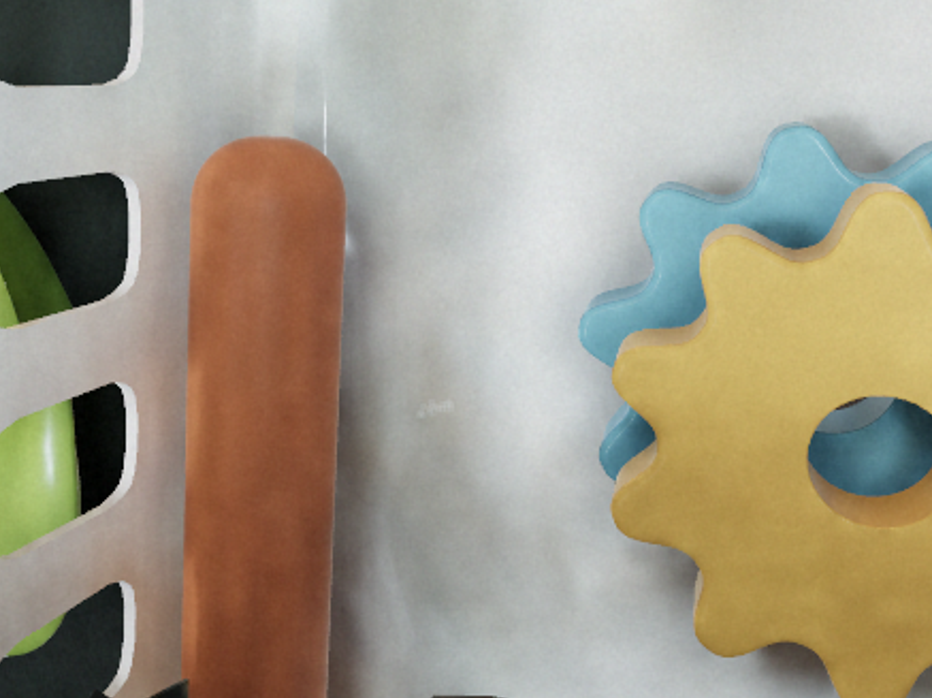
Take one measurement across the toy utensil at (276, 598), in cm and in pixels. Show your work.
Real size ≈ 1.8 cm
Opposite edges: (183, 596), (330, 600)
Size in pixels = sqrt((330 - 183)^2 + (600 - 596)^2) = 147 px
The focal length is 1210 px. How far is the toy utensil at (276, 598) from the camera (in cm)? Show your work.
Depth = focal length * real size / size in pixels = 1210 * 1.8 / 147 = 14.8 cm
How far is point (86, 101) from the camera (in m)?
0.132
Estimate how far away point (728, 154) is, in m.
0.137
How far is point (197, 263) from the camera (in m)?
0.143
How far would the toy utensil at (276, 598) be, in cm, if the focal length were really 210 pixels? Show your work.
Depth = focal length * real size / size in pixels = 210 * 1.8 / 147 = 2.6 cm
